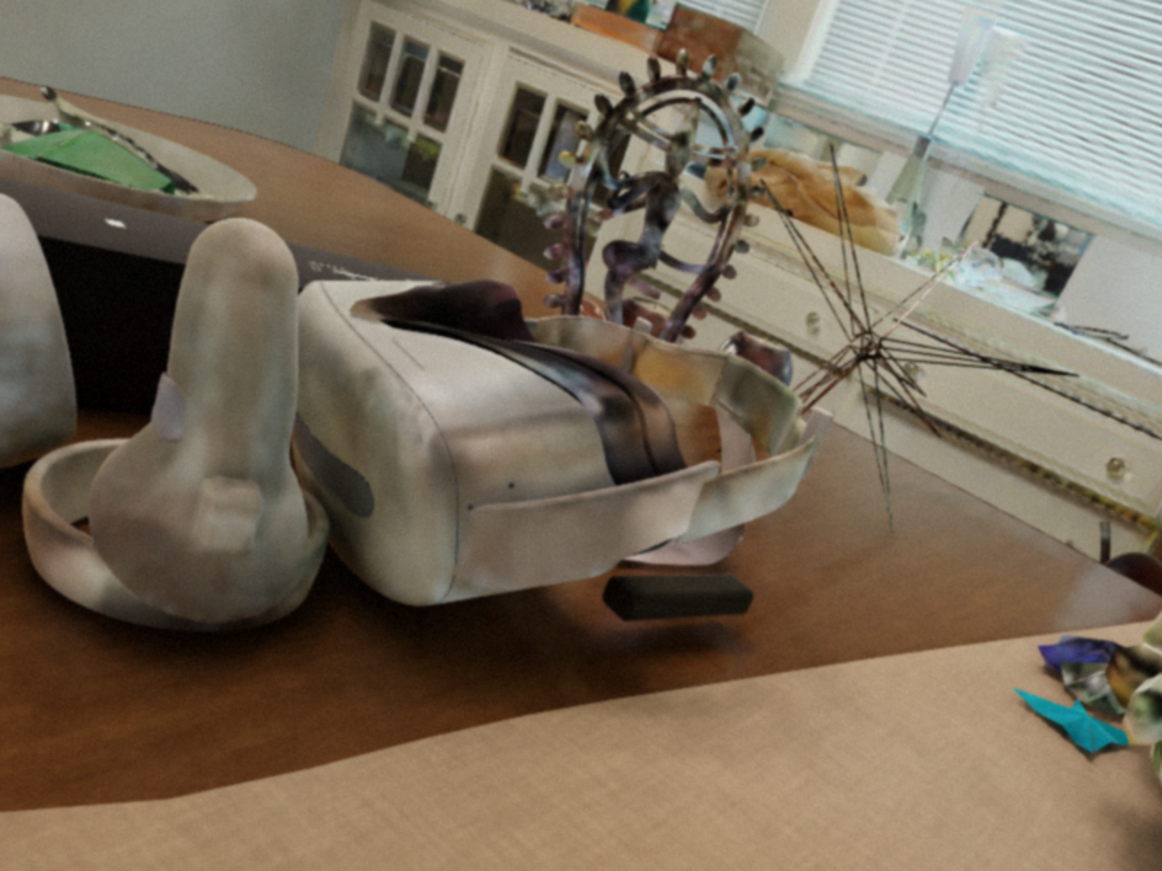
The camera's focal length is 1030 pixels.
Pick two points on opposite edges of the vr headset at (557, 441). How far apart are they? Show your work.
True size ≈ 20.3 cm
Edge pixels: (292, 444), (822, 439)
Size in pixels = sqrt((822 - 292)^2 + (444 - 439)^2) = 530 px
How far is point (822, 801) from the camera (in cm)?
36.2
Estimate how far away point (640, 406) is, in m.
0.365
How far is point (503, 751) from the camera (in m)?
0.324
